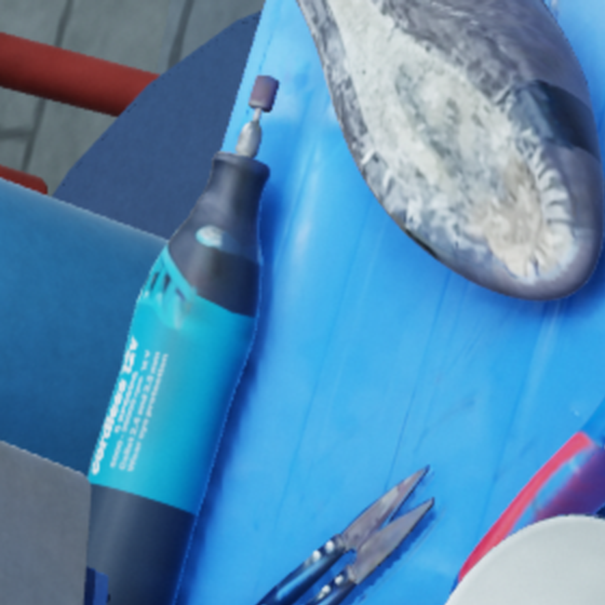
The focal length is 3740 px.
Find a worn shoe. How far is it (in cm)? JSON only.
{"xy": [437, 104], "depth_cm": 127.5}
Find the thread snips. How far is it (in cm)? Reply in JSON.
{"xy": [381, 539], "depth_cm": 129.7}
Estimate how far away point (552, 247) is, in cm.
124.1
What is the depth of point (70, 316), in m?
1.530
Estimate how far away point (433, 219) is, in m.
1.277
